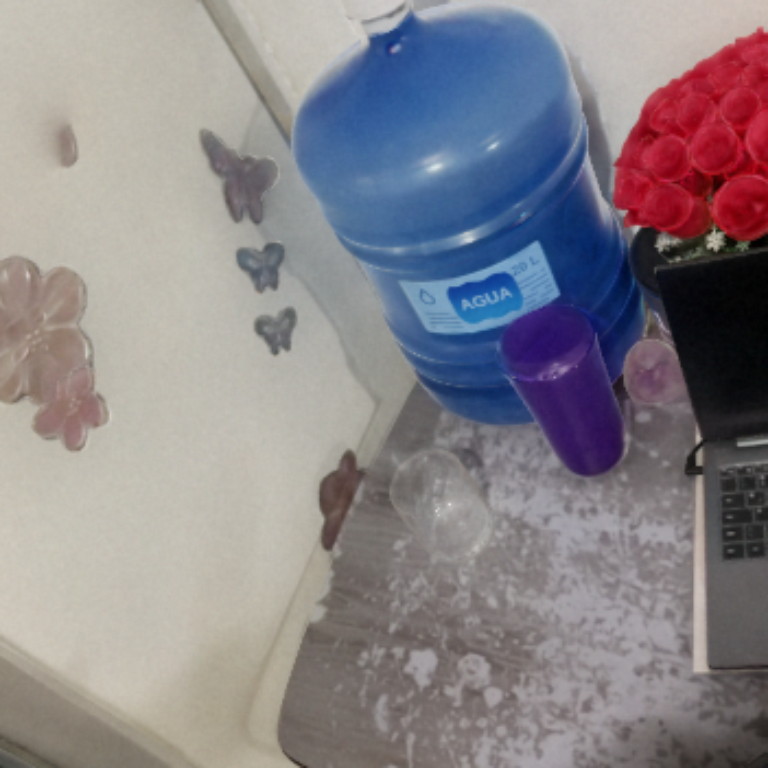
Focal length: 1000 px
- true length of the purple cup located at (552, 335): 7 in
- grip width for the purple cup located at (552, 335): 3 in
- viewer distance to the big blue water jug located at (425, 191): 33 in
- depth at the purple cup located at (552, 335): 39 in
